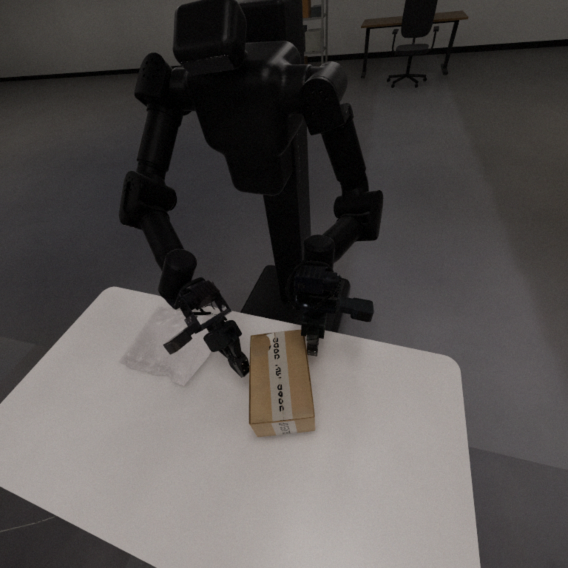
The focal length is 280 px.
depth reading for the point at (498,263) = 202 cm
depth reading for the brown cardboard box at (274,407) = 62 cm
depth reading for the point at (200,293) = 68 cm
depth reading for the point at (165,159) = 80 cm
